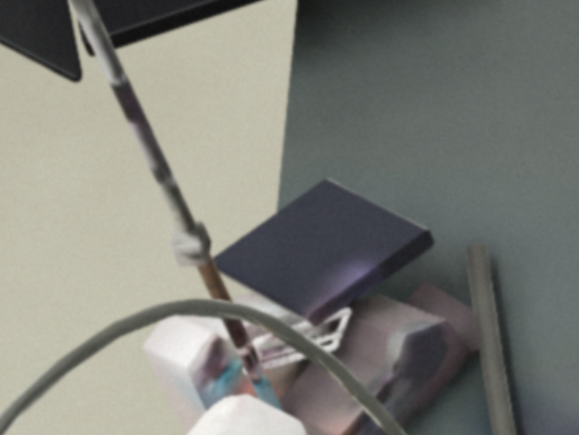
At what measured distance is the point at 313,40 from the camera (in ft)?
6.42

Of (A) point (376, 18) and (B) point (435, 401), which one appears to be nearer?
(B) point (435, 401)

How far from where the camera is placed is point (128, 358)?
2.87 m

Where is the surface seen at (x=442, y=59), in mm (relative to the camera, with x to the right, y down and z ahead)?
(90, -93, 1923)

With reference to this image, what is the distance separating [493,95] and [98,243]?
1.11m

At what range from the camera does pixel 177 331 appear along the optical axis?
172.8cm

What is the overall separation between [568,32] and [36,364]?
1.08 meters

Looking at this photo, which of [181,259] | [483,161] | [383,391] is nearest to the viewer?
[181,259]

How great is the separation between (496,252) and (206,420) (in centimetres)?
27.0

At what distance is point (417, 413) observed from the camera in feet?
5.80

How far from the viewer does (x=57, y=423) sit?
285.0 centimetres

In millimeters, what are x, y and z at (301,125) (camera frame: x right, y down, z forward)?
(7, -54, 1920)

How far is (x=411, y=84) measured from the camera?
1.92 meters

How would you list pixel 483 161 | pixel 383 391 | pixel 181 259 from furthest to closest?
pixel 483 161
pixel 383 391
pixel 181 259

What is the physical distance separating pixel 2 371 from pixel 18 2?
99.7cm

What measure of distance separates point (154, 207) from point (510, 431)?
1.28 metres

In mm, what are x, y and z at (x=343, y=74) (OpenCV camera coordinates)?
(32, -84, 1935)

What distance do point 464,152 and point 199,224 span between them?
0.992 feet

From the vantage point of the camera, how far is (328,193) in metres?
1.81

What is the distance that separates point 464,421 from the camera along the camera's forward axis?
1761 mm

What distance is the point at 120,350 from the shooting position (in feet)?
9.45

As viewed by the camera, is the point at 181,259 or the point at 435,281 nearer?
the point at 181,259
